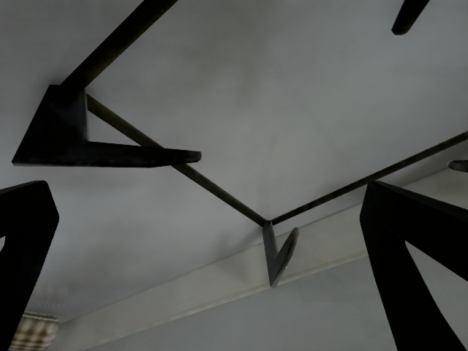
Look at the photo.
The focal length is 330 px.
Query: By how much should the gripper move forward to bring its tips level with the surface at (62, 100)? (Unit: centimeters) Tell me briefly.
Result: Approx. 9.4 centimetres.
Query: By how much should the gripper move forward to bring its tips level with the surface at (26, 137)? (Unit: centimeters) Tell me briefly.
Result: Approx. 6.5 centimetres.
Query: By how much should the gripper move forward to bring its tips level with the surface at (257, 297)? (Unit: centimeters) Tell me briefly.
Result: Approx. 13.5 centimetres.
Query: Shift needed to aim at the surface at (257, 297), excluding any forward motion? (Unit: centimeters) Tell me briefly.
Result: It needs 3.1 centimetres to the right and 21.6 centimetres down.
Query: How far must I translate sideways so my jaws align with the surface at (26, 137)? (Unit: centimeters) Tell me briefly.
Result: Estimate: 9.1 centimetres to the left.
Query: Does the surface at (62, 100) appear on the left or right relative to the tool tip? Tell me briefly.
Result: Easy: left.
